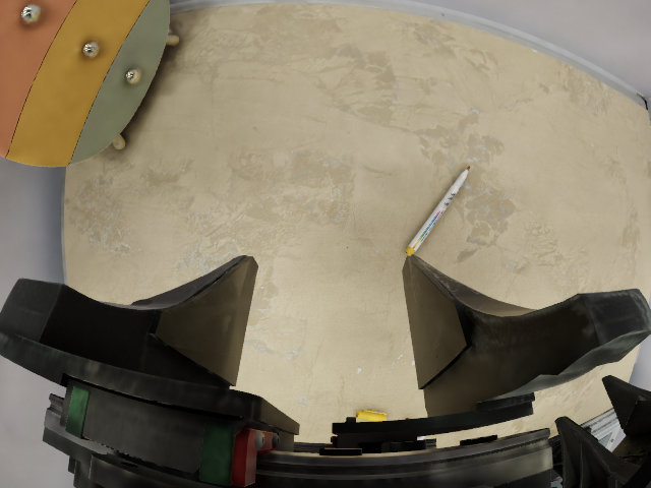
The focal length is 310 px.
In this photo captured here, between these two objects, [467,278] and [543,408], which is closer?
[467,278]

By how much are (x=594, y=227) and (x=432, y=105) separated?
13.72 inches

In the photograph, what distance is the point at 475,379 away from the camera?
0.234ft

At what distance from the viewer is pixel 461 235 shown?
354 mm

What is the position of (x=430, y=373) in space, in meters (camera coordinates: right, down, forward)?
(0.040, 0.049, 0.104)

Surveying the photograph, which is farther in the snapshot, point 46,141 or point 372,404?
point 372,404

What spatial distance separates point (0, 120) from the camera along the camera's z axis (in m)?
0.124

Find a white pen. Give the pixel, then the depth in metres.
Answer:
(430, 222), 0.339 metres

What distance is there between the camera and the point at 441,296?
0.095m

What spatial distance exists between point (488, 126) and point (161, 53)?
1.375 ft

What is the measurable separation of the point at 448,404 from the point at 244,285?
0.324 feet

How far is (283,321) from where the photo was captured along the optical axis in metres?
0.347

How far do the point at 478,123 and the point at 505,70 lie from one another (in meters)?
0.111

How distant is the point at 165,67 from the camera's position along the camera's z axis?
12.20 inches

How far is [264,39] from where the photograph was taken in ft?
1.039

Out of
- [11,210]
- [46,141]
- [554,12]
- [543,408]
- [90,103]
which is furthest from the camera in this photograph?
[543,408]

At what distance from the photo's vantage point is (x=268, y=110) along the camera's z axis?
326 millimetres

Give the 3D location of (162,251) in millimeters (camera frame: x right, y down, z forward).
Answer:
(-194, 9, 330)
